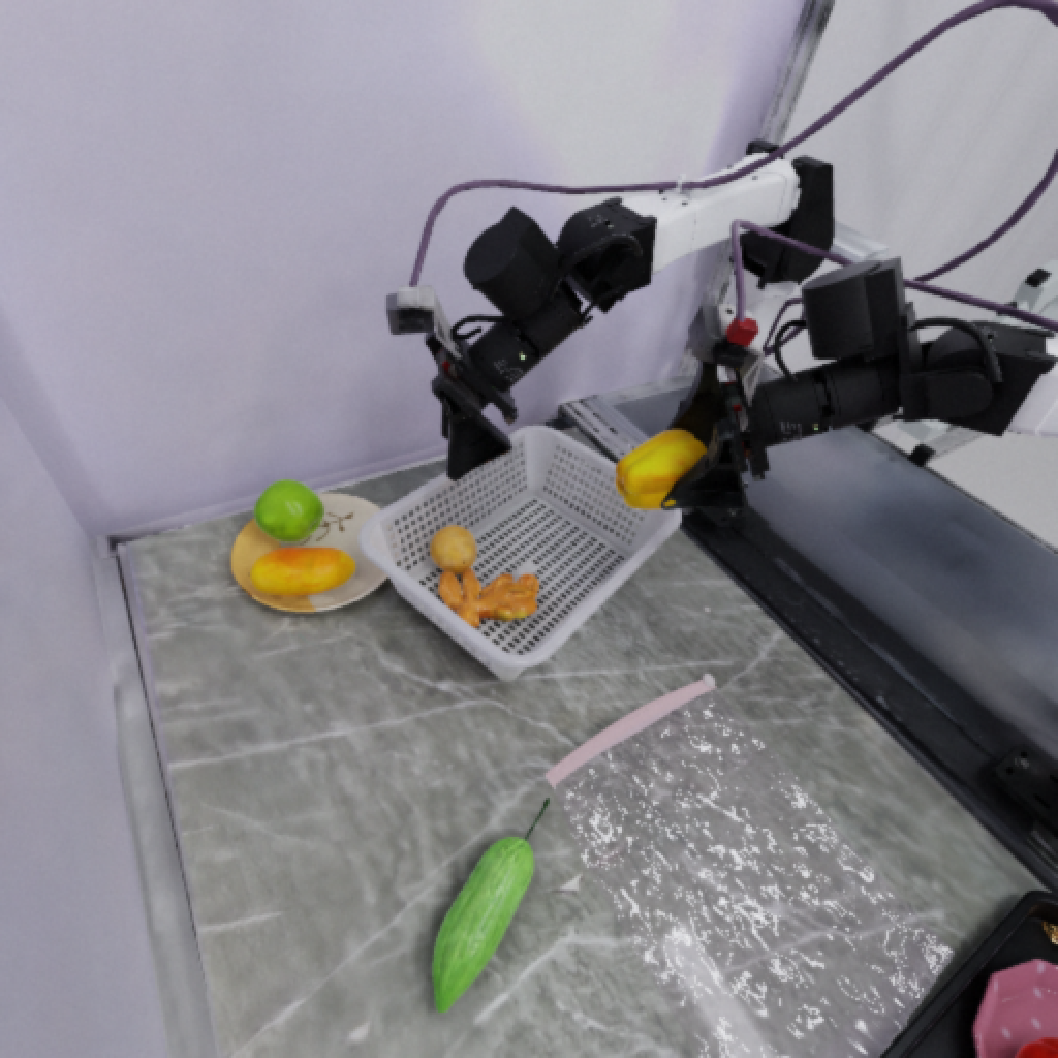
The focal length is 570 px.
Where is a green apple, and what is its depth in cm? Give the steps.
Location: (277, 503)
Endpoints: (265, 489), (310, 535)
Size in pixels = √((310 - 265)² + (535 - 489)²) = 64 px
Real size ≈ 7.7 cm
Distance from the camera = focal length · real size / size in pixels = 570 · 7.7 / 64 = 68.6 cm
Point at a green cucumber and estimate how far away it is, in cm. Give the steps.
Location: (474, 947)
Endpoints: (463, 889), (514, 915)
Size in pixels = √((514 - 463)² + (915 - 889)²) = 57 px
Real size ≈ 4.7 cm
Distance from the camera = focal length · real size / size in pixels = 570 · 4.7 / 57 = 47.0 cm
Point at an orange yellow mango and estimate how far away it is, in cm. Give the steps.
Location: (290, 573)
Endpoints: (301, 548), (301, 594)
Size in pixels = 594 - 548 = 46 px
Real size ≈ 5.5 cm
Distance from the camera = focal length · real size / size in pixels = 570 · 5.5 / 46 = 68.2 cm
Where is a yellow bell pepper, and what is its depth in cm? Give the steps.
Location: (641, 472)
Endpoints: (626, 502), (683, 429)
Size in pixels = √((683 - 626)² + (502 - 429)²) = 93 px
Real size ≈ 8.9 cm
Distance from the camera = focal length · real size / size in pixels = 570 · 8.9 / 93 = 54.5 cm
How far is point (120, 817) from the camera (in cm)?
50.1
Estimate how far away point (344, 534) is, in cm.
77.4
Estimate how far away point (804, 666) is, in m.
0.724
